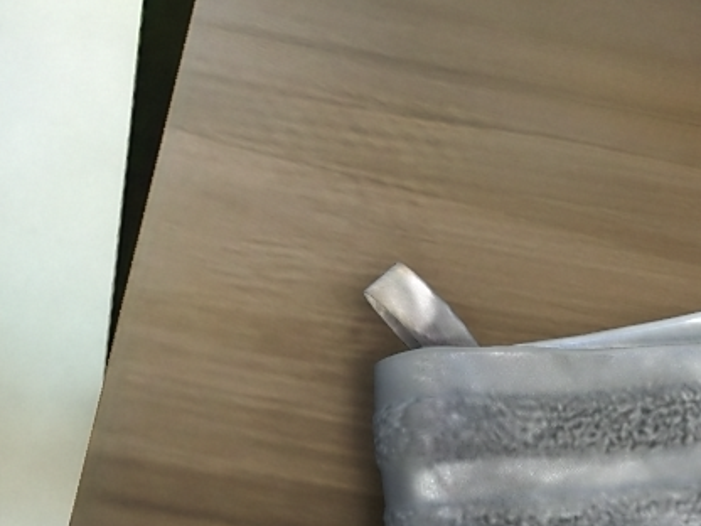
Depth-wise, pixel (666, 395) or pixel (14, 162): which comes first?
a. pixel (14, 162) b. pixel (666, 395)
b
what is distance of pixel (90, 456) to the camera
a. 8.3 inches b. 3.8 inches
a
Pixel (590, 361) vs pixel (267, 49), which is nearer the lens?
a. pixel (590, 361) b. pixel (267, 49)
a
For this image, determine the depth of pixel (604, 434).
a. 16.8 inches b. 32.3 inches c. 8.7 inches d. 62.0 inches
c
